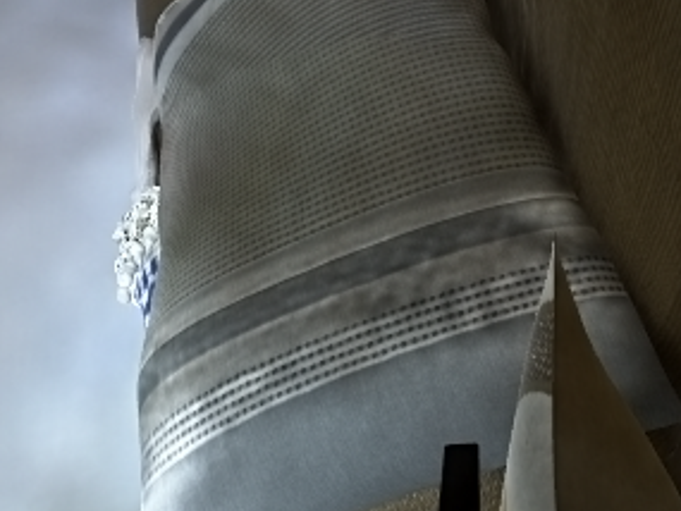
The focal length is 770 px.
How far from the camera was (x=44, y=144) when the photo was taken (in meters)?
1.585

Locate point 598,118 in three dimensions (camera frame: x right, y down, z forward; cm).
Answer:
(13.7, -7.1, 39.7)

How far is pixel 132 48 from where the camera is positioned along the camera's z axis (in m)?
1.729

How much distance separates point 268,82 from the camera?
600 millimetres

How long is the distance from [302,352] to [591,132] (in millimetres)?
199

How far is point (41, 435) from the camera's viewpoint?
122.5 cm

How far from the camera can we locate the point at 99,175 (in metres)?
1.530

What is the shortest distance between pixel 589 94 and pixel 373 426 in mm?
209

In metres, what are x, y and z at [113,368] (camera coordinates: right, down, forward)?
(-0.340, 0.184, 1.283)

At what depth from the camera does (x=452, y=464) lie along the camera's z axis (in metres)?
0.145

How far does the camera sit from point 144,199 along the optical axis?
91.2 cm

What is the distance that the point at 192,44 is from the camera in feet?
2.297

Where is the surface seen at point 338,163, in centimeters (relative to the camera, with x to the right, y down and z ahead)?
(0.4, -5.6, 51.0)

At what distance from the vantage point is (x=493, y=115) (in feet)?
1.610
